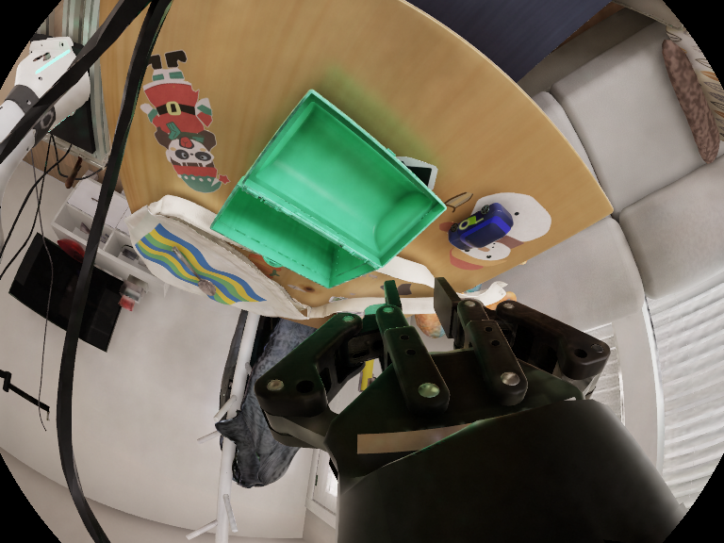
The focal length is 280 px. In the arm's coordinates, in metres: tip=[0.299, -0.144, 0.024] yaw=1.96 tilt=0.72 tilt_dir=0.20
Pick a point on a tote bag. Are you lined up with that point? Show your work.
Tote bag: at (214, 254)
Spot straight below the gripper: (416, 186)
Gap right in the picture ≈ -0.269 m
Gap up in the picture ≈ -0.137 m
Picture right, in the arm's axes = (cos(yaw), sin(yaw)) = (cos(1.96), sin(1.96)) = (-0.379, 0.925)
Picture up, in the arm's axes = (-sin(yaw), cos(yaw)) = (-0.925, -0.379)
Move = gap right × picture right + gap up × picture up = -0.269 × (-0.379, 0.925) + (-0.137) × (-0.925, -0.379) = (0.229, -0.197) m
Target = tip + move = (0.299, -0.144) + (0.229, -0.197) = (0.528, -0.341) m
Length of the move = √(0.229² + (-0.197)²) = 0.302 m
Lined up (within 0.02 m)? 0.302 ≥ 0.02, so no
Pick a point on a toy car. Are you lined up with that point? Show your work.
Toy car: at (495, 216)
Spot straight below the gripper: (416, 186)
Gap right in the picture ≈ 0.075 m
Gap up in the picture ≈ -0.021 m
Picture right, in the arm's axes = (cos(yaw), sin(yaw)) = (cos(1.96), sin(1.96)) = (-0.379, 0.925)
Picture up, in the arm's axes = (-sin(yaw), cos(yaw)) = (-0.925, -0.379)
Move = gap right × picture right + gap up × picture up = 0.075 × (-0.379, 0.925) + (-0.021) × (-0.925, -0.379) = (-0.009, 0.077) m
Target = tip + move = (0.299, -0.144) + (-0.009, 0.077) = (0.290, -0.067) m
Length of the move = √((-0.009)² + 0.077²) = 0.078 m
Lined up (within 0.02 m)? 0.078 ≥ 0.02, so no
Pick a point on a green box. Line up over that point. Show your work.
Green box: at (323, 214)
Spot straight below the gripper: (416, 186)
Gap right in the picture ≈ -0.072 m
Gap up in the picture ≈ -0.006 m
Picture right, in the arm's axes = (cos(yaw), sin(yaw)) = (cos(1.96), sin(1.96)) = (-0.379, 0.925)
Picture up, in the arm's axes = (-sin(yaw), cos(yaw)) = (-0.925, -0.379)
Move = gap right × picture right + gap up × picture up = -0.072 × (-0.379, 0.925) + (-0.006) × (-0.925, -0.379) = (0.033, -0.064) m
Target = tip + move = (0.299, -0.144) + (0.033, -0.064) = (0.332, -0.208) m
Length of the move = √(0.033² + (-0.064)²) = 0.072 m
Lined up to begin with (within 0.02 m)? 0.072 ≥ 0.02, so no
